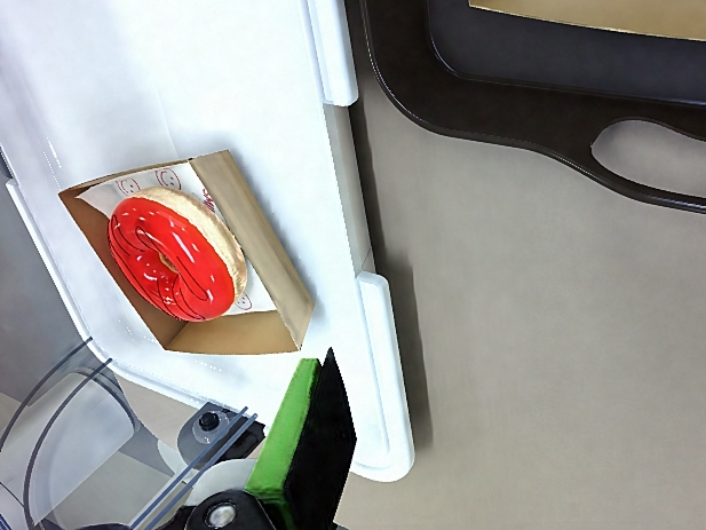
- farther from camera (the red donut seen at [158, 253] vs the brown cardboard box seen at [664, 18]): The red donut.
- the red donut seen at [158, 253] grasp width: 90 millimeters.
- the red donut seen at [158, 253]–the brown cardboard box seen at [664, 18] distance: 351 millimeters.
